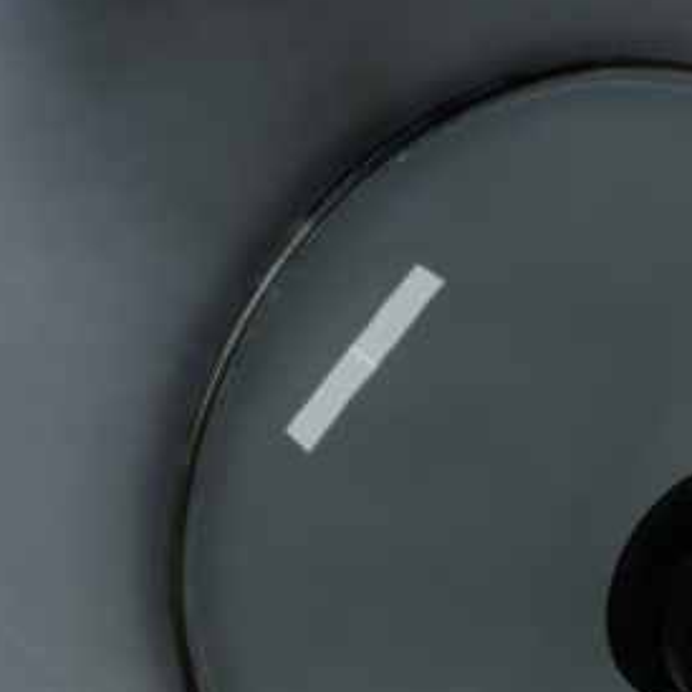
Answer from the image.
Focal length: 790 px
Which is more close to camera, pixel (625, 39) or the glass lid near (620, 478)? The glass lid near (620, 478) is nearer the lens.
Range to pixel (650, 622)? 15.4 cm, roughly.
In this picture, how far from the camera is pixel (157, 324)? Roughly 17.2 cm from the viewpoint.
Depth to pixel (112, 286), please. I'd say 17.0 cm.
